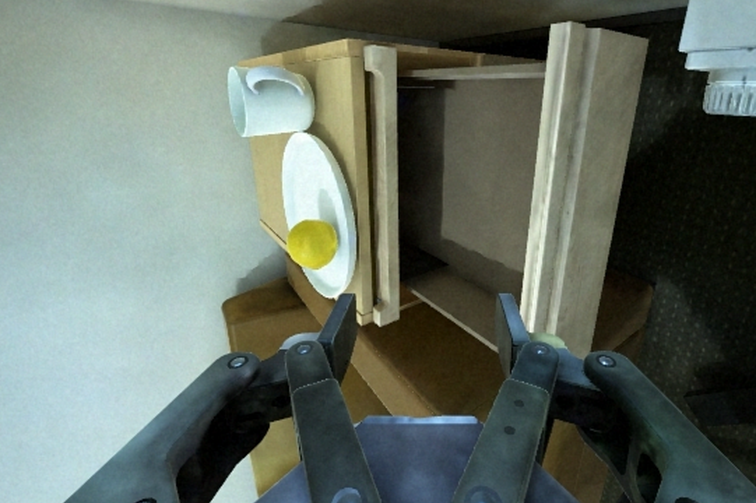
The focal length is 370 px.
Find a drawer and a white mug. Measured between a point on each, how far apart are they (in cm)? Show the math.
Drawer: at (384, 81), depth ≈ 45.0 cm
White mug: at (275, 92), depth ≈ 49.1 cm
Gap across the image ≈ 15.0 cm
Depth gap = 49.1 − 45.0 = 4.1 cm
Straight-line distance = √(gap across the image² + depth gap²) = √(15.0² + 4.1²) = 15.6 cm
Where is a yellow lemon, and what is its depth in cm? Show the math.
Position in the image: (317, 245)
Opposite edges: (286, 244), (336, 244)
Size in the image = 336 − 286 = 50 px
Physical size ≈ 6.7 cm
Distance from the camera = focal length × physical size ÷ size in the image = 370 × 6.7 ÷ 50 = 49.6 cm
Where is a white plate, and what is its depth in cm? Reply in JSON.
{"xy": [309, 190], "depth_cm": 60.9}
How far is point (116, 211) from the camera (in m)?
0.810
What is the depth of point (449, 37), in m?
1.091
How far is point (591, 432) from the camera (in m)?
0.114
